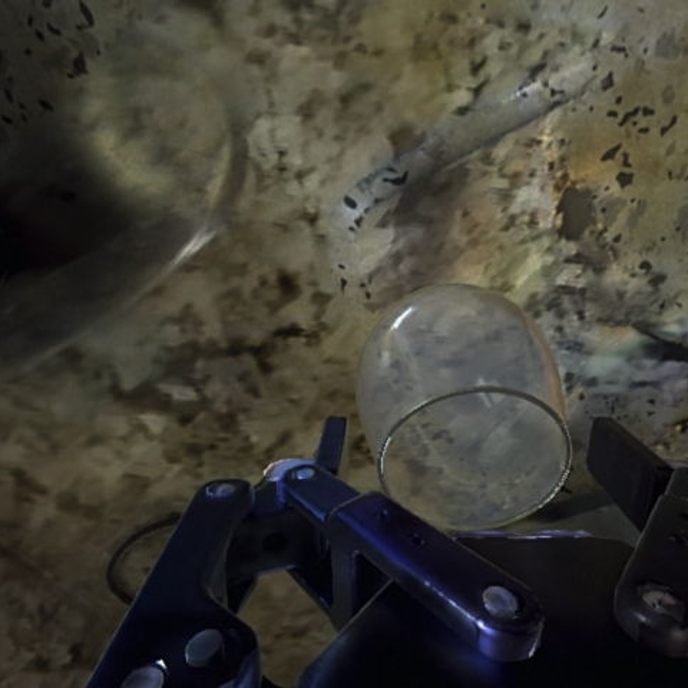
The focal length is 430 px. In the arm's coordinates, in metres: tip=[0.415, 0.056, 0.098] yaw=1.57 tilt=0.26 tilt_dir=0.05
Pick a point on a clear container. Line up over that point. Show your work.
Clear container: at (436, 407)
Spot straight below the gripper: (443, 345)
Gap right in the image ≈ -0.002 m
Gap up in the image ≈ -0.034 m
Image right, in the arm's axes = (cos(yaw), sin(yaw)) = (cos(1.57), sin(1.57)) = (0.001, 1.000)
Image up, in the arm's axes = (-sin(yaw), cos(yaw)) = (-1.000, 0.001)
Move = gap right × image right + gap up × image up = -0.002 × (0.001, 1.000) + (-0.034) × (-1.000, 0.001) = (0.034, -0.002) m
New position = tip + move = (0.415, 0.056) + (0.034, -0.002) = (0.449, 0.054) m
Length of the move = √(0.034² + (-0.002)²) = 0.034 m
Lined up before moving (within 0.02 m)? 0.034 ≥ 0.02, so no
